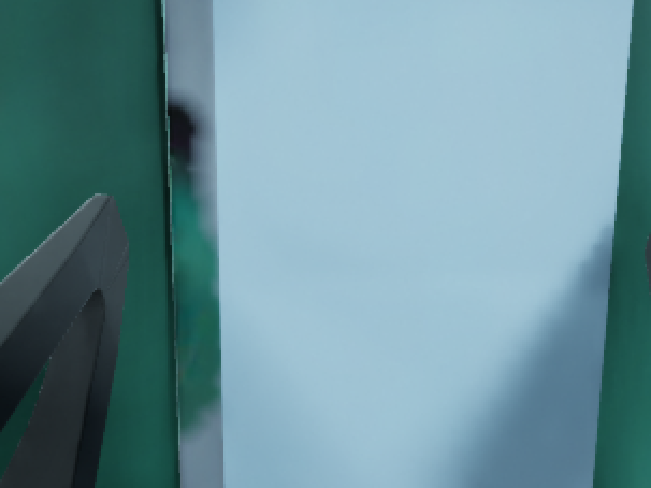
**Find the depth of the mobile phone @ <387, 435>. Measure in cm. Just the number.**
15.2

**Estimate the camera's range to the spot at <630, 192>. Measure in cm. Just the number.**
14.6

**How much distance separates the camera from the spot at <293, 377> in cm? Just the number.**
15.0

**Measure how far the spot at <263, 119> and the mobile phone @ <387, 435> are from each other. Measure in cm. Just the number.**
6.2

**Tell me which of the spot at <69, 484> and the spot at <467, 383> sits nearer to the lens.**
spot at <69, 484>

**Work out which of the spot at <531, 454> and the spot at <546, 44> is closer to the camera.**
spot at <546, 44>

**The spot at <263, 119> is less than 30 cm from camera, true?**
Yes.

**what's the real distance the spot at <69, 484> to the spot at <546, 44>
Measure in cm. Just the number.**
9.9

